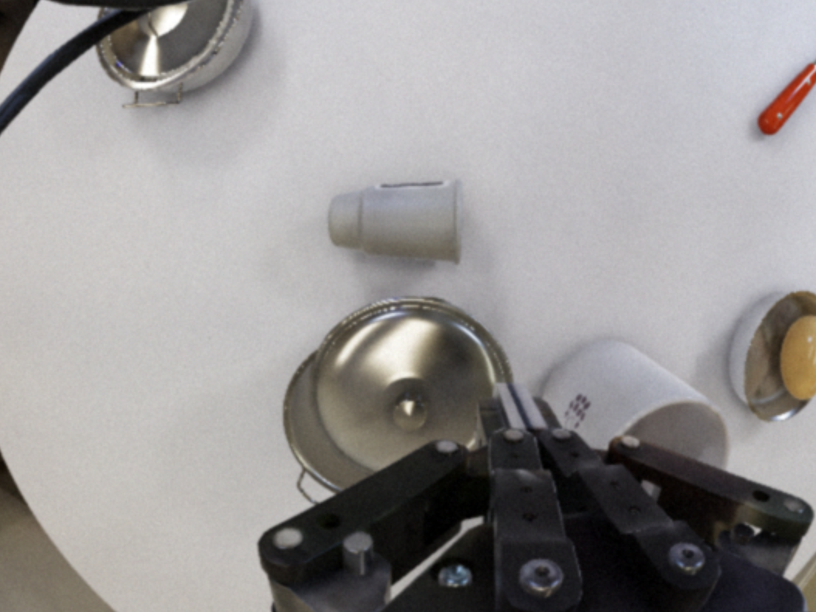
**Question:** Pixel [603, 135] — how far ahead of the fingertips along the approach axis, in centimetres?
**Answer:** 12.6 centimetres

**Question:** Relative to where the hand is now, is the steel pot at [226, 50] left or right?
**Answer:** left

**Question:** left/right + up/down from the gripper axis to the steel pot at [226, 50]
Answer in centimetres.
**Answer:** 14.1 centimetres left, 16.1 centimetres up

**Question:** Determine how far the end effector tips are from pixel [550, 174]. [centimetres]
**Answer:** 15.9 centimetres

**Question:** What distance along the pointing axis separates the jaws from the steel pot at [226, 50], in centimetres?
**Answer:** 10.4 centimetres

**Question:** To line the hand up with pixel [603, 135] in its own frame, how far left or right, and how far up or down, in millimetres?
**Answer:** 81 millimetres right, 113 millimetres up

